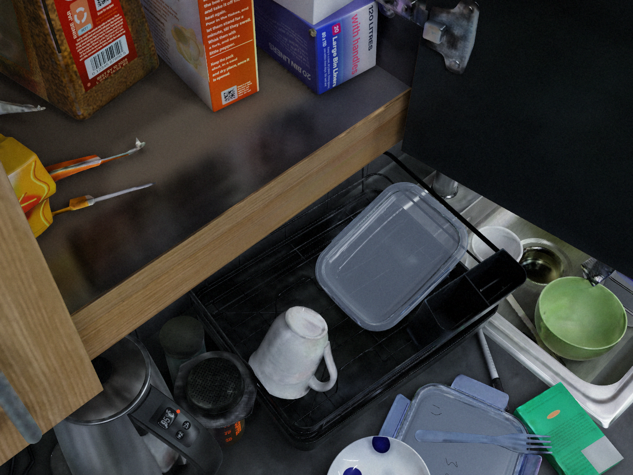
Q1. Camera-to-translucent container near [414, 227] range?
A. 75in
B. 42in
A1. B

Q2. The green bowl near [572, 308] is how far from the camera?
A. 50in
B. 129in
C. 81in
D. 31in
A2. A

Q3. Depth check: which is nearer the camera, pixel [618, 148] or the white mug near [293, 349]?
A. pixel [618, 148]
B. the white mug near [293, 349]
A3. A

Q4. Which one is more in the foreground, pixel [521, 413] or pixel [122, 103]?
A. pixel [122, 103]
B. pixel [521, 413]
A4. A

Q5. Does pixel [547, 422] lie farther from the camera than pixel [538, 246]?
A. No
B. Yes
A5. A

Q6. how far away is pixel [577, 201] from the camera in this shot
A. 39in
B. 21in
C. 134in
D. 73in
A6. B

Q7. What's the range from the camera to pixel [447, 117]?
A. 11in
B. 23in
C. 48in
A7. B

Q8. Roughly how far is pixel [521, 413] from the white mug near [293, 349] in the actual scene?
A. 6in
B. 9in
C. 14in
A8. C

